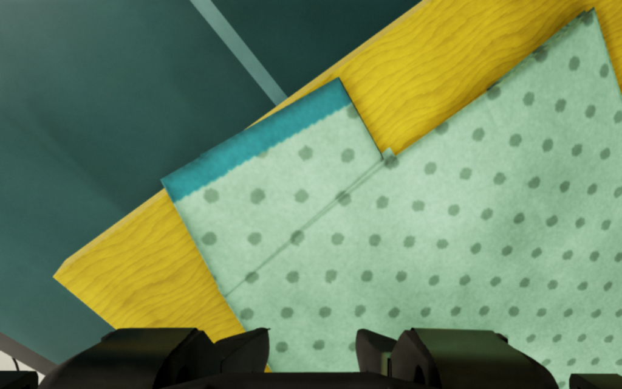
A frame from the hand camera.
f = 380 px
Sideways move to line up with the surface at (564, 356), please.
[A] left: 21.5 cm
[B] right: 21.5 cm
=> [B] right: 21.5 cm
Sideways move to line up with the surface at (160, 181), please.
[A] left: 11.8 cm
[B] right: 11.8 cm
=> [A] left: 11.8 cm
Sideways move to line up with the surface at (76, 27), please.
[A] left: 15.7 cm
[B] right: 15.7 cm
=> [A] left: 15.7 cm
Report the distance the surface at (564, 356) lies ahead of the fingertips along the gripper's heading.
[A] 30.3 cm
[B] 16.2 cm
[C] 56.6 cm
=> [B] 16.2 cm
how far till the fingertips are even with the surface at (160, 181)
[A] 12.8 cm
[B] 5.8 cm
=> [A] 12.8 cm
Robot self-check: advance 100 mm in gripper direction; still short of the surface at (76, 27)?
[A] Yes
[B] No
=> [B] No
